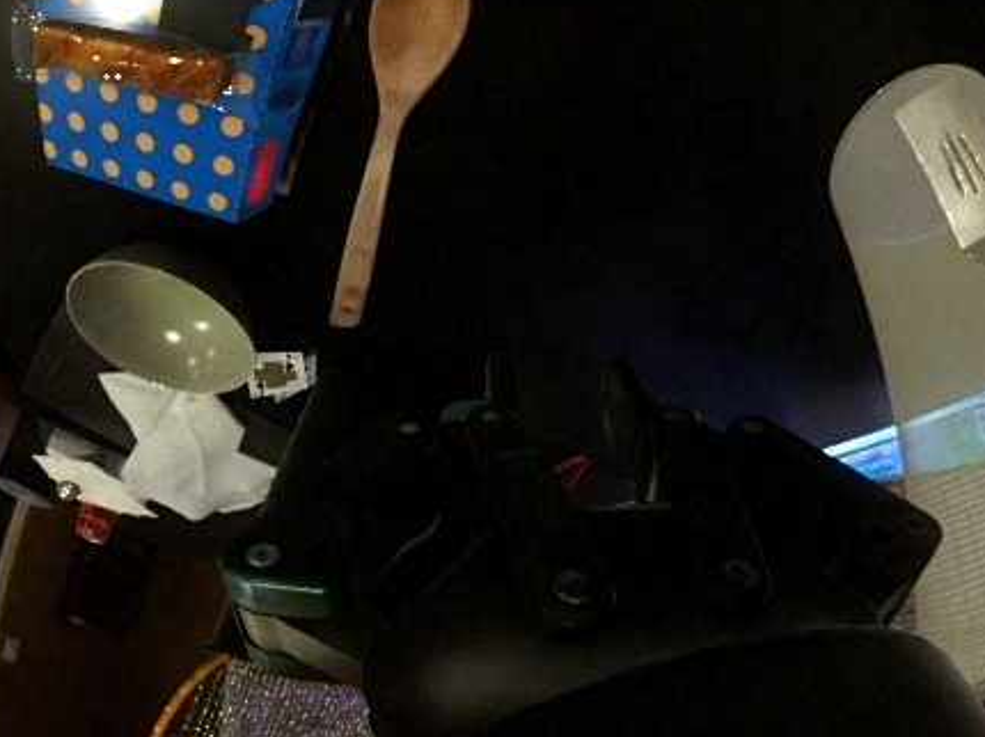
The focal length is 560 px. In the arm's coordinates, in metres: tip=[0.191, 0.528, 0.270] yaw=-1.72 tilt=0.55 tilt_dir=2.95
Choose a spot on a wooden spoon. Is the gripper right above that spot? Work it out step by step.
Wooden spoon: at (408, 10)
Where the gripper would land: (533, 85)
Error right in the image: about -0.066 m
Error up in the image: about 0.045 m
Image right, in the arm's axes = (cos(yaw), sin(yaw)) = (cos(-1.72), sin(-1.72)) = (-0.149, -0.989)
Image up, in the arm's axes = (-sin(yaw), cos(yaw)) = (0.989, -0.149)
Move = error right * image right + error up * image up = -0.066 * (-0.149, -0.989) + 0.045 * (0.989, -0.149) = (0.054, 0.059) m
Target = tip + move = (0.191, 0.528) + (0.054, 0.059) = (0.245, 0.587) m
Length of the move = sqrt(0.054^2 + 0.059^2) = 0.080 m
Lined up (within 0.02 m)? 0.080 >= 0.02, so no
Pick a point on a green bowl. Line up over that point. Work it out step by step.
Green bowl: at (177, 339)
Where the gripper would land: (533, 85)
Error right in the image: about -0.290 m
Error up in the image: about -0.228 m
Image right, in the arm's axes = (cos(yaw), sin(yaw)) = (cos(-1.72), sin(-1.72)) = (-0.149, -0.989)
Image up, in the arm's axes = (-sin(yaw), cos(yaw)) = (0.989, -0.149)
Move = error right * image right + error up * image up = -0.290 * (-0.149, -0.989) + (-0.228) * (0.989, -0.149) = (-0.182, 0.321) m
Target = tip + move = (0.191, 0.528) + (-0.182, 0.321) = (0.009, 0.849) m
Length of the move = sqrt((-0.182)^2 + 0.321^2) = 0.369 m
Lined up already (within 0.02 m)? 0.369 >= 0.02, so no
